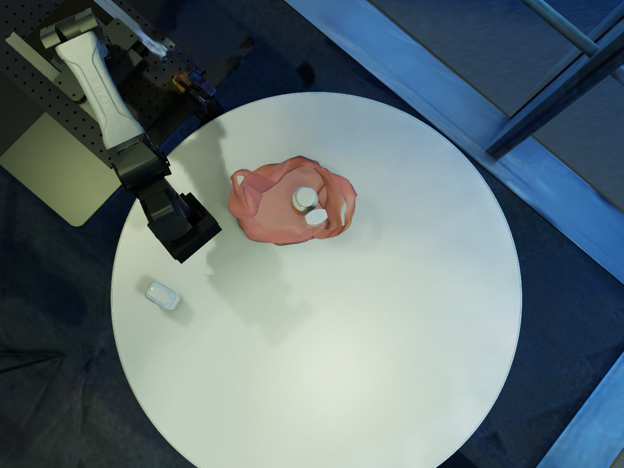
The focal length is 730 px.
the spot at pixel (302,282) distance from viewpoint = 1.62 m
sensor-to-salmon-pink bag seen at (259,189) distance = 1.55 m
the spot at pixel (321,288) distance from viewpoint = 1.62 m
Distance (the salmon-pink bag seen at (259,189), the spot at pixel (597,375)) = 1.74 m
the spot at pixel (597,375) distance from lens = 2.70 m
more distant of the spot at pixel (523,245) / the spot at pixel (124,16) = the spot at pixel (523,245)
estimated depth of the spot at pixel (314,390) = 1.59 m
